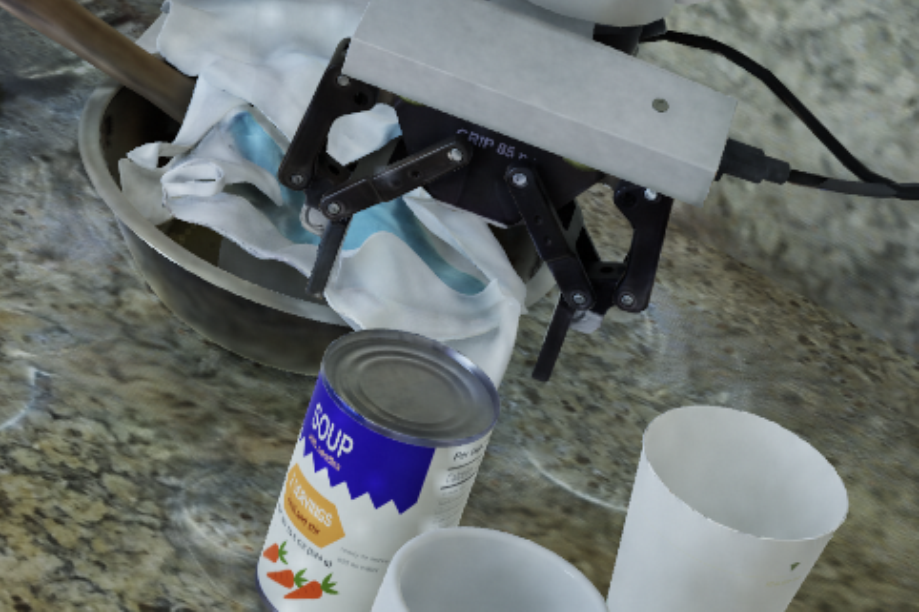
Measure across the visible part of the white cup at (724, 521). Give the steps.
Actual size ≈ 8.0 cm
Endpoints: (631, 501), (827, 544)
Size in the image = √((827 − 631)² + (544 − 501)²) = 201 px
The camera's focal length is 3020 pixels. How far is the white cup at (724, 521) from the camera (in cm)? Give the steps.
Distance = focal length × actual size / size in the image = 3020 × 8.0 / 201 = 120.2 cm
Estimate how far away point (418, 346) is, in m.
1.249
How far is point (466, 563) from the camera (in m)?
1.165
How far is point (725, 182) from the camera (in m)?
1.588
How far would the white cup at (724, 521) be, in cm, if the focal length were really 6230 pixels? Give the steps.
Distance = focal length × actual size / size in the image = 6230 × 8.0 / 201 = 248.0 cm
